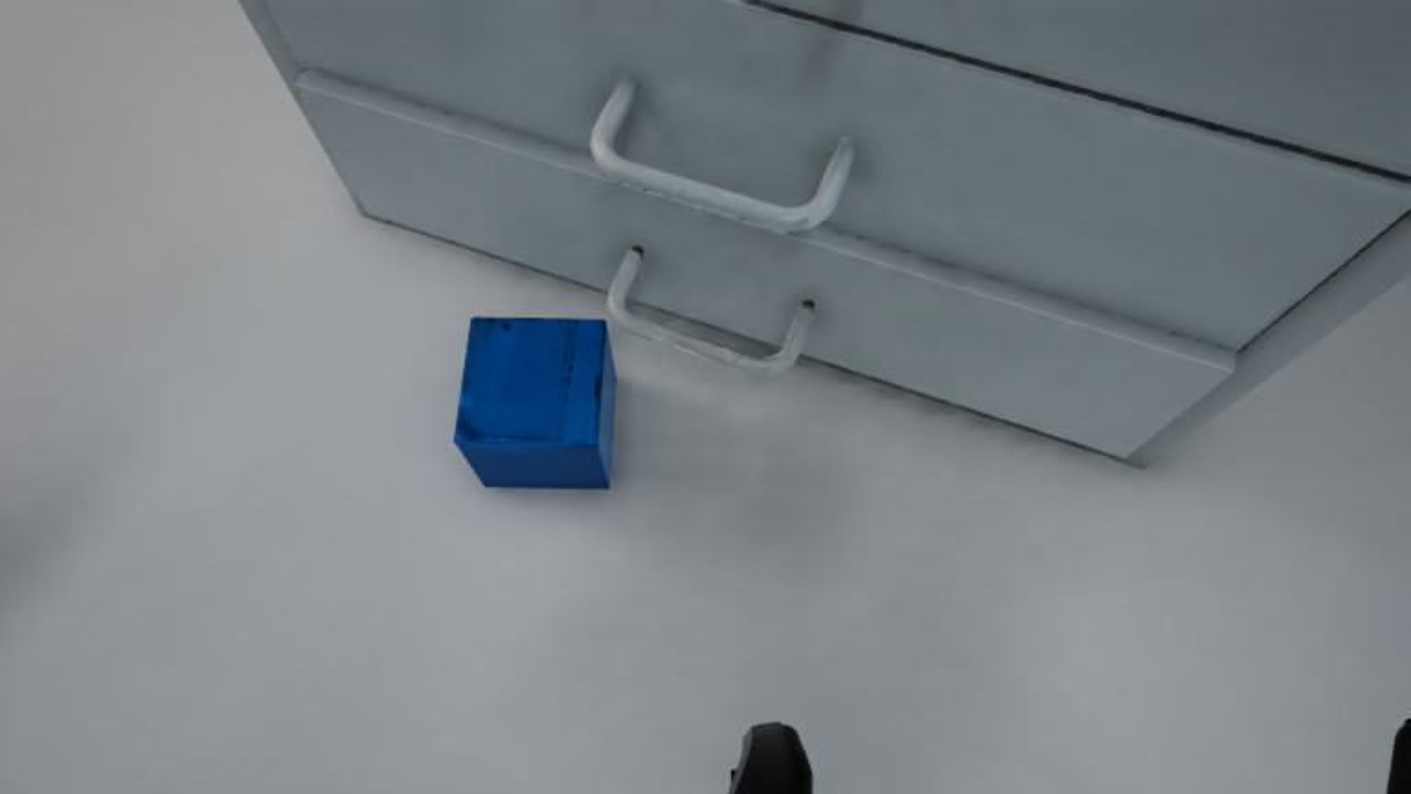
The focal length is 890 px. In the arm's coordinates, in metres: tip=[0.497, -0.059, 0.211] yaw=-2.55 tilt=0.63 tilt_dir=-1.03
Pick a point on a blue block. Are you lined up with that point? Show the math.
Blue block: at (530, 386)
Going straight down, the gripper lands: below the picture
Offset right in the picture ≈ -0.105 m
Offset up in the picture ≈ 0.127 m
Picture right, in the arm's axes = (cos(yaw), sin(yaw)) = (cos(-2.55), sin(-2.55)) = (-0.830, -0.558)
Picture up, in the arm's axes = (-sin(yaw), cos(yaw)) = (0.558, -0.830)
Move = offset right × picture right + offset up × picture up = -0.105 × (-0.830, -0.558) + 0.127 × (0.558, -0.830) = (0.158, -0.047) m
New position = tip + move = (0.497, -0.059) + (0.158, -0.047) = (0.655, -0.106) m
Distance to move = √(0.158² + (-0.047)²) = 0.165 m
Lined up (within 0.02 m)? 0.165 ≥ 0.02, so no
